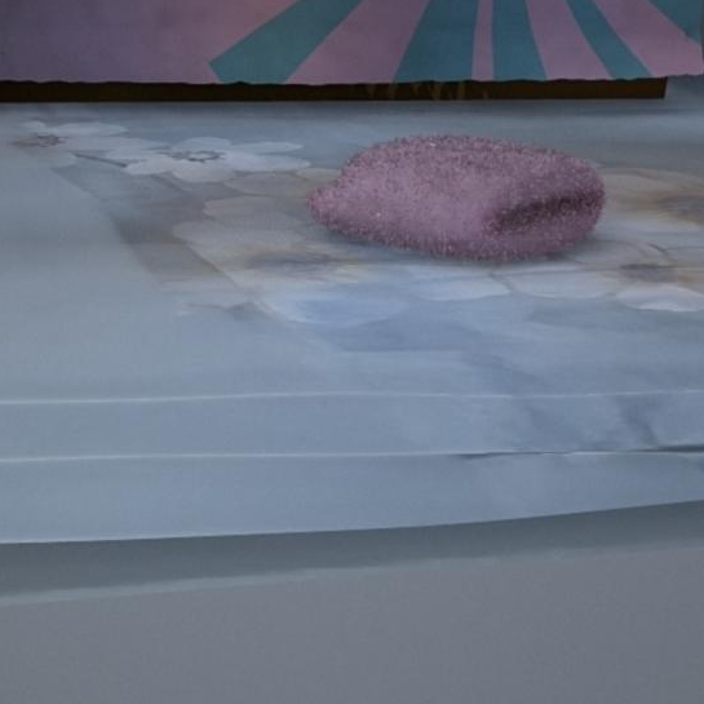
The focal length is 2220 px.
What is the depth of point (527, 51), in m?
0.877
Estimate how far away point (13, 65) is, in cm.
84.7
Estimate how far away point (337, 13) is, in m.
0.866
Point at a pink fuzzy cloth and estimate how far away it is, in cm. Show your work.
Pixel: (519, 211)
Opposite edges: (328, 181), (601, 214)
Apparent size = √((601 - 328)² + (214 - 181)²) = 275 px
Physical size ≈ 7.8 cm
Distance from the camera = focal length × physical size / apparent size = 2220 × 7.8 / 275 = 63.0 cm
